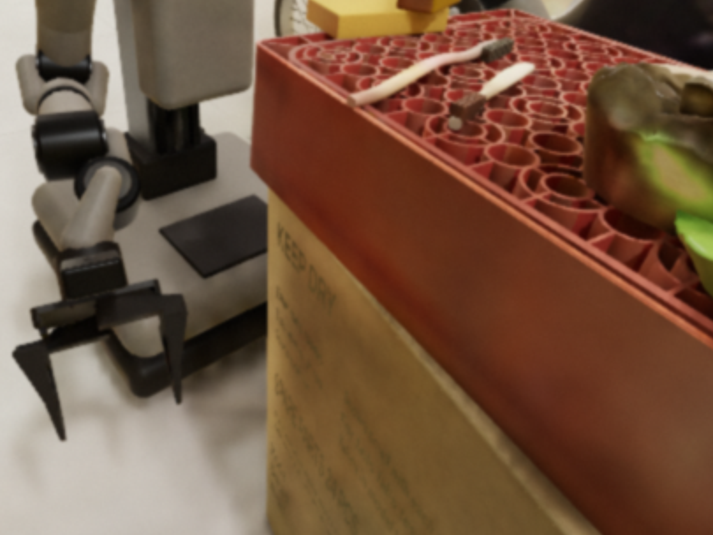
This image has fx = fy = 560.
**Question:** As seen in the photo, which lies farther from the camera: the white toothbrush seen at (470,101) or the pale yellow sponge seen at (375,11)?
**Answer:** the pale yellow sponge

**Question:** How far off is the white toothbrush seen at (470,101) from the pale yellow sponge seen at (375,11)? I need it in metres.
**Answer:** 0.176 m

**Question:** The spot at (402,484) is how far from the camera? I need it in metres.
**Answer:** 0.409 m

